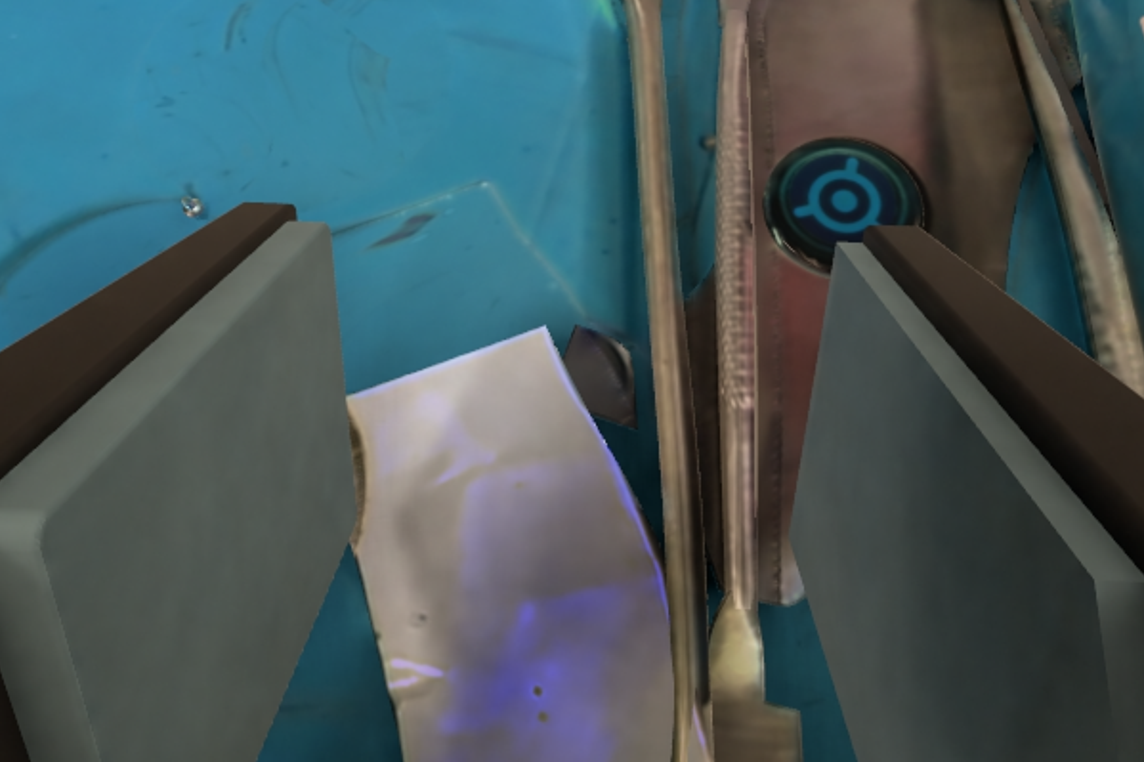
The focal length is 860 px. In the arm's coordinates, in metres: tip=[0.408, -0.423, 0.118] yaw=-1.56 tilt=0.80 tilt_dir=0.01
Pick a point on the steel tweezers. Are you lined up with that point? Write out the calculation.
Steel tweezers: pixel (1095, 293)
Going straight down, the gripper lands at: (574, 451)
Offset right in the picture ≈ 0.056 m
Offset up in the picture ≈ 0.019 m
Picture right, in the arm's axes = (cos(yaw), sin(yaw)) = (cos(-1.56), sin(-1.56)) = (0.011, -1.000)
Picture up, in the arm's axes = (-sin(yaw), cos(yaw)) = (1.000, 0.011)
Move = offset right × picture right + offset up × picture up = 0.056 × (0.011, -1.000) + 0.019 × (1.000, 0.011) = (0.020, -0.056) m
Goal = tip + move = (0.408, -0.423) + (0.020, -0.056) = (0.428, -0.479) m
Distance to move = √(0.020² + (-0.056)²) = 0.059 m
Lined up (within 0.02 m)? 0.059 ≥ 0.02, so no
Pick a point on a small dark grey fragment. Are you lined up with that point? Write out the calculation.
Small dark grey fragment: pixel (614, 402)
Going straight down, the gripper lands at: (574, 451)
Offset right in the picture ≈ 0.004 m
Offset up in the picture ≈ 0.007 m
Picture right, in the arm's axes = (cos(yaw), sin(yaw)) = (cos(-1.56), sin(-1.56)) = (0.011, -1.000)
Picture up, in the arm's axes = (-sin(yaw), cos(yaw)) = (1.000, 0.011)
Move = offset right × picture right + offset up × picture up = 0.004 × (0.011, -1.000) + 0.007 × (1.000, 0.011) = (0.007, -0.004) m
Goal = tip + move = (0.408, -0.423) + (0.007, -0.004) = (0.415, -0.427) m
Distance to move = √(0.007² + (-0.004)²) = 0.008 m
Lined up (within 0.02 m)? 0.008 < 0.02, so yes
